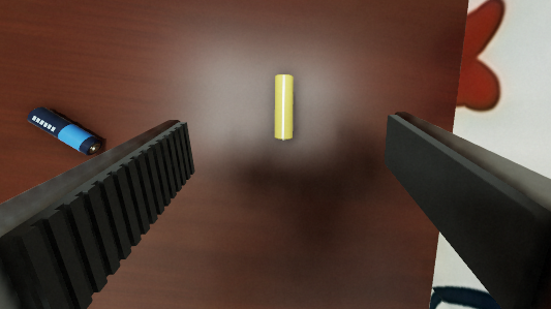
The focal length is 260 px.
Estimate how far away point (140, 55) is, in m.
0.203
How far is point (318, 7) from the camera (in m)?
0.208
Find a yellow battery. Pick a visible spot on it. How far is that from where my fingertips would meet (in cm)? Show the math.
Where the fingertips would meet: at (289, 133), depth ≈ 11.2 cm
Yellow battery: at (280, 120), depth ≈ 19.6 cm
Forward = object depth - fingertip depth = 19.6 - 11.2 = 8.4 cm
Right of the fingertips ≈ -1.0 cm
Down from the fingertips ≈ -0.8 cm
Straight-line distance = sqrt(forward^2 + right^2 + down^2) = sqrt(8.4^2 + (-1.0)^2 + (-0.8)^2) = 8.5 cm
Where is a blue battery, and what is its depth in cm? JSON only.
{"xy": [57, 126], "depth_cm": 18.9}
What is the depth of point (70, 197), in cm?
4.7
